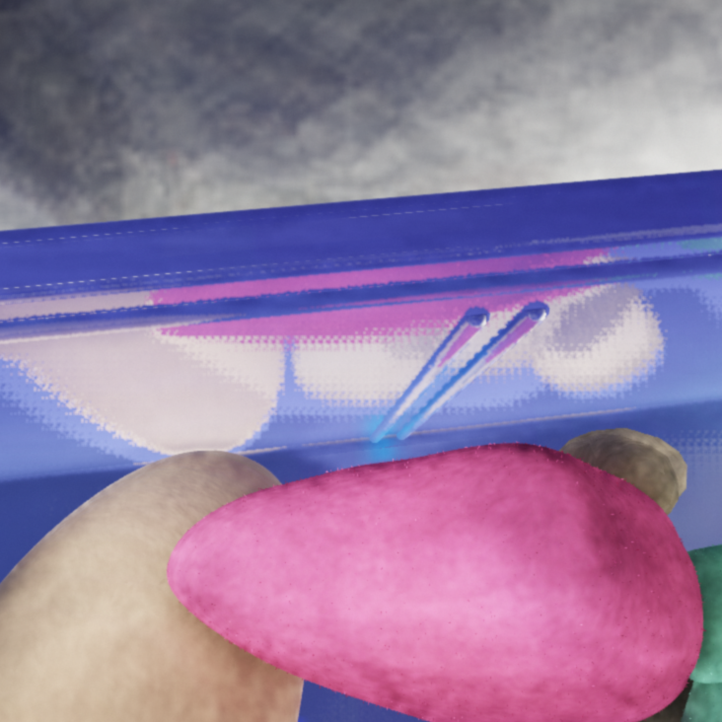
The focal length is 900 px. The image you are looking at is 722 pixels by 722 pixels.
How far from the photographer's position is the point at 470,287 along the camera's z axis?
80 mm

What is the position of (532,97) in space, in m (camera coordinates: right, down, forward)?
(0.019, -0.029, 0.100)

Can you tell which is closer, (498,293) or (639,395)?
(498,293)

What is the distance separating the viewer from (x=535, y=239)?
7.3 cm

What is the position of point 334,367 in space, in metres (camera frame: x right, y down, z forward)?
(-0.003, 0.001, 0.107)

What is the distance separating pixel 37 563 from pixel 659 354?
0.328 ft

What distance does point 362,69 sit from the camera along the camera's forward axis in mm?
88

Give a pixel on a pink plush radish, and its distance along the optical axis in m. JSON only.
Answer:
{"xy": [531, 620], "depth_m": 0.103}

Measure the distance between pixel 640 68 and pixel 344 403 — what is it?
0.067 metres

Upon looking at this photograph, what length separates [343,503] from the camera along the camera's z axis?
0.393 ft

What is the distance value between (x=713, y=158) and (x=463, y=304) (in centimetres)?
7.2

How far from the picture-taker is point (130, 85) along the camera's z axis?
0.285ft

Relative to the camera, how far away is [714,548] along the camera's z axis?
137 millimetres

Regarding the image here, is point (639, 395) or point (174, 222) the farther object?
point (639, 395)

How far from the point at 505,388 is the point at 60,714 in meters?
0.080

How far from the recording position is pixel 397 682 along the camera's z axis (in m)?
0.114

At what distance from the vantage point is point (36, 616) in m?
0.133

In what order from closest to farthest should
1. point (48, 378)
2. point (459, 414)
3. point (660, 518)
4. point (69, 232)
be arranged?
point (69, 232)
point (48, 378)
point (660, 518)
point (459, 414)
